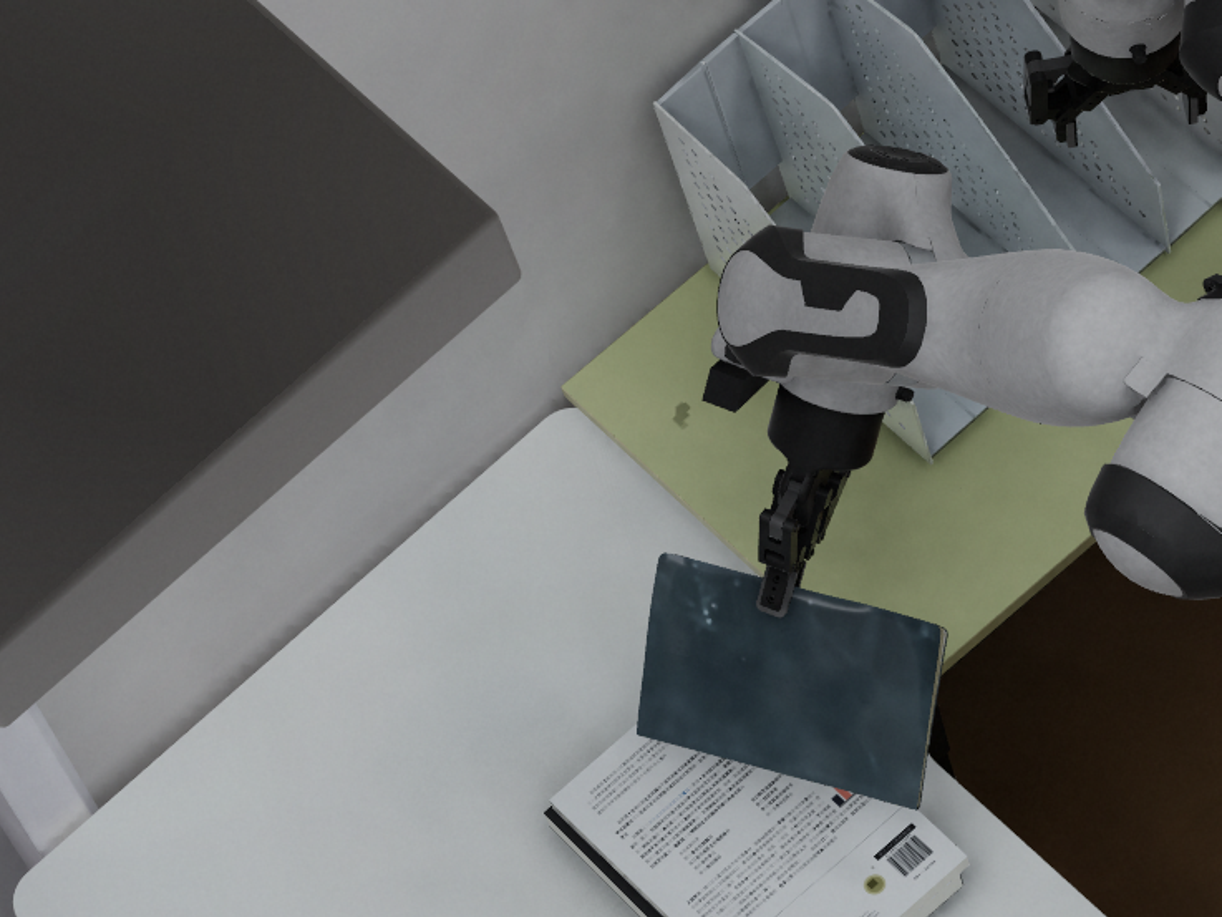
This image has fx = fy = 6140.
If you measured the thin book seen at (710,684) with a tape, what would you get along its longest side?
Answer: 0.7 ft
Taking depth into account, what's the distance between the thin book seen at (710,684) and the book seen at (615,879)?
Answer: 0.6 ft
